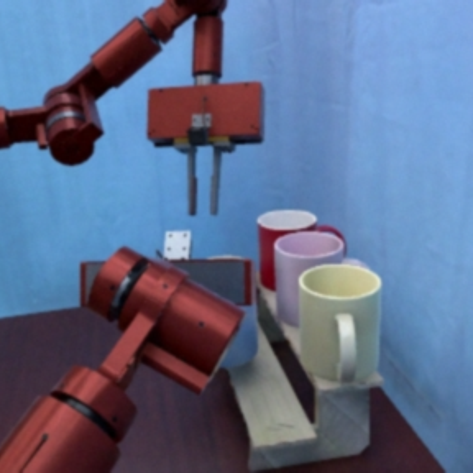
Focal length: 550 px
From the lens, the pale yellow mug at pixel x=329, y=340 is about 550mm away.
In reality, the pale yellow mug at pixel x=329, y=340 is 78mm wide.
